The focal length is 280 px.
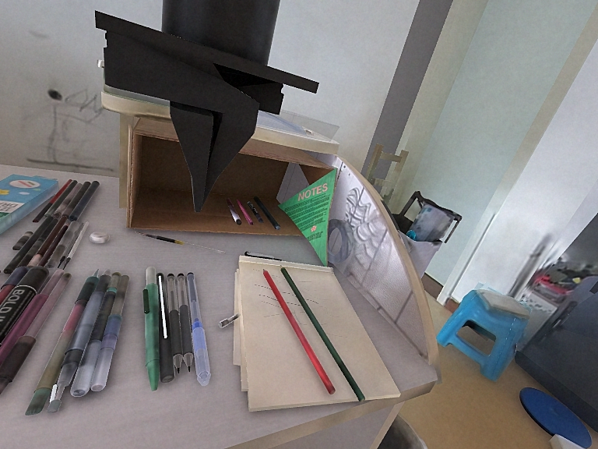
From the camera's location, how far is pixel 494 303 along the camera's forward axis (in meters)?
1.270

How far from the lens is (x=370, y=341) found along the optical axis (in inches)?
11.26

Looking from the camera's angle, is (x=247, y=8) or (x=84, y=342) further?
(x=84, y=342)

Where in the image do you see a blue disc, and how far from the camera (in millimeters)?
(560,417), 1187 millimeters

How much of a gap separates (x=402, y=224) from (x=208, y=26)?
386 mm

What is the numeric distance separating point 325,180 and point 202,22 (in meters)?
0.344

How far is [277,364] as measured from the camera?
232 millimetres

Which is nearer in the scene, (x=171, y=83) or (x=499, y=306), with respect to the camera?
(x=171, y=83)

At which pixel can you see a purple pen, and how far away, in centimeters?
(32,312), 21.6 centimeters

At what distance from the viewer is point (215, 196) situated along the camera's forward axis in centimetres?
54.8

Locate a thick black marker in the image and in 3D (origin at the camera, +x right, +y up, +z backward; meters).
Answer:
(33, 282), at (-0.230, -0.050, -0.239)

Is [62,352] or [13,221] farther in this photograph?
[13,221]

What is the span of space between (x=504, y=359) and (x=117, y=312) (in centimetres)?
163.1

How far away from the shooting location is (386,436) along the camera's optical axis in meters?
0.736

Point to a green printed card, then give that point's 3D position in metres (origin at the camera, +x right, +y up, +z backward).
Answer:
(313, 210), at (0.024, 0.023, -0.465)

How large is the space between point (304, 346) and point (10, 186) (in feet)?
1.416

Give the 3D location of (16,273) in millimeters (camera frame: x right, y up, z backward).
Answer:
(-251, -44, -246)

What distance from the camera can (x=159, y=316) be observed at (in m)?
0.245

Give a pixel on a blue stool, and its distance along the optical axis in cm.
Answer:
[496, 323], 132.2 cm

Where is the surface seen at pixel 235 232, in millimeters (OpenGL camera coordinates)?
(-99, -13, -429)

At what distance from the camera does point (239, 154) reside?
0.545 m

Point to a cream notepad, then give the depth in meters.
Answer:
[272, 346], 0.248 meters

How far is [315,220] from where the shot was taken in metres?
0.447
